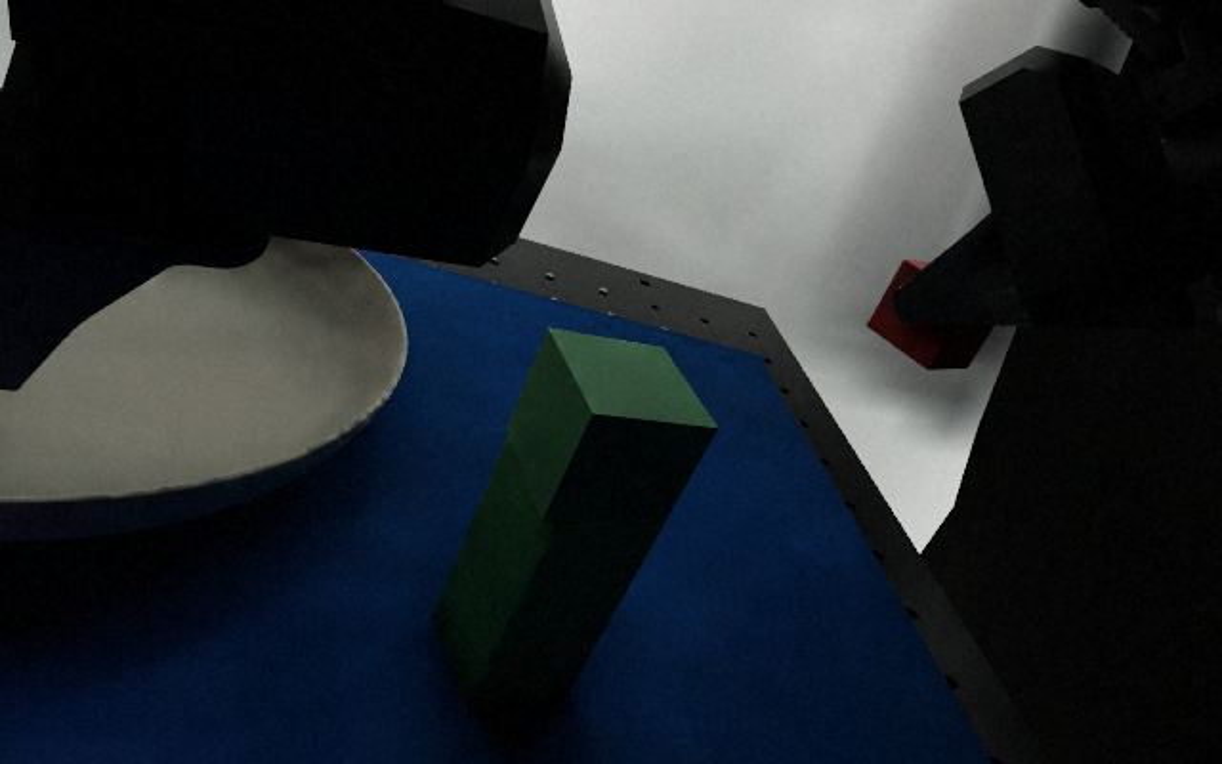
> What gripper opening do I need for the green cube located at x=596, y=449 in centimetres?
4.3 centimeters
> the depth at the green block in centimetres?
18.4 centimeters
> What is the depth value of the green cube located at x=596, y=449 in centimetres?
16.1 centimeters
> how far between the green cube located at x=596, y=449 and the green block located at x=520, y=623
Answer in centimetres.
4.8 centimeters
